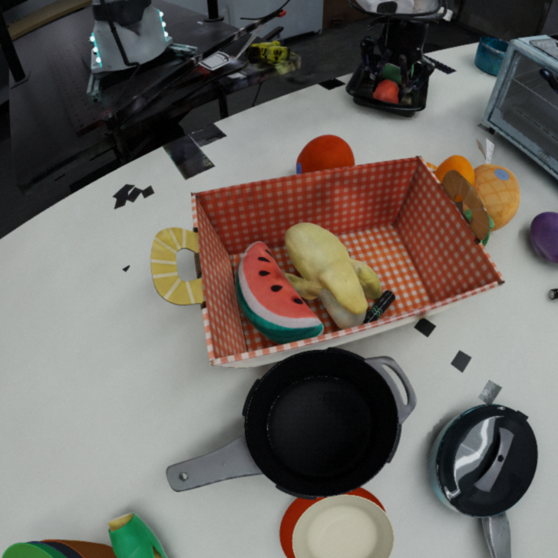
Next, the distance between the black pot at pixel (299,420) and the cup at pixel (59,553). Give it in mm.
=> About 245 millimetres
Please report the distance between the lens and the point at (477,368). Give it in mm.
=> About 332 millimetres
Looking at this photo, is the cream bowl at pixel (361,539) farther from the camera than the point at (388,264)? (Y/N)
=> N
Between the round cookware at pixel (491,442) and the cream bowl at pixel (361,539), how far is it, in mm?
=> About 146 millimetres
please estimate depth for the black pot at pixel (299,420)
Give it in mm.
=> About 315 millimetres
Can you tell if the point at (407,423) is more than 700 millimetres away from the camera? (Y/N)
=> N
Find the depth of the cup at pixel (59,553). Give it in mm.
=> About 168 millimetres
